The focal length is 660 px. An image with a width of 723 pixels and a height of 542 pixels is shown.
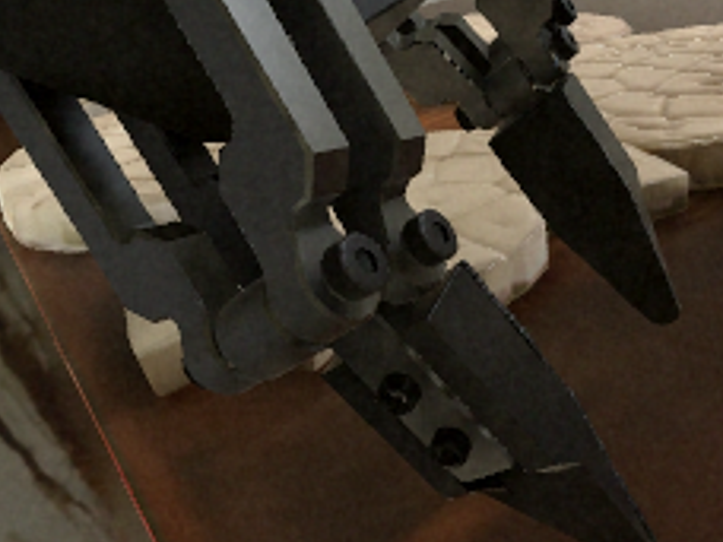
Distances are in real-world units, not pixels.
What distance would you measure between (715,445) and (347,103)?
0.571 ft

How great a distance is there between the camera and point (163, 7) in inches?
2.97

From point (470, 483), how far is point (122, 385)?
0.234 metres

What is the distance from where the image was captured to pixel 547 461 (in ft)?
0.255

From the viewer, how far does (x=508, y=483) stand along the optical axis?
0.092 metres

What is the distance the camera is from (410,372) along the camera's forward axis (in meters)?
0.079

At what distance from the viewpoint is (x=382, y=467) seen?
0.704 ft

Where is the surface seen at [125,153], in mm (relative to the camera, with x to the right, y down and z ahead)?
(-155, -78, 505)

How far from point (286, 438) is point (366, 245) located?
18.7 centimetres

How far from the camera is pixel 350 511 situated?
0.202 m

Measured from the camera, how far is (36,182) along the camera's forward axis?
48.5cm

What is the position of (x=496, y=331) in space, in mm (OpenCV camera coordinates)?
(17, 8, 81)

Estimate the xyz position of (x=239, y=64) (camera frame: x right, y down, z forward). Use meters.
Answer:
(-0.010, -0.018, 0.062)

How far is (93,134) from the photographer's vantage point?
86 millimetres

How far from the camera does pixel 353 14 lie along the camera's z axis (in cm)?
7.5
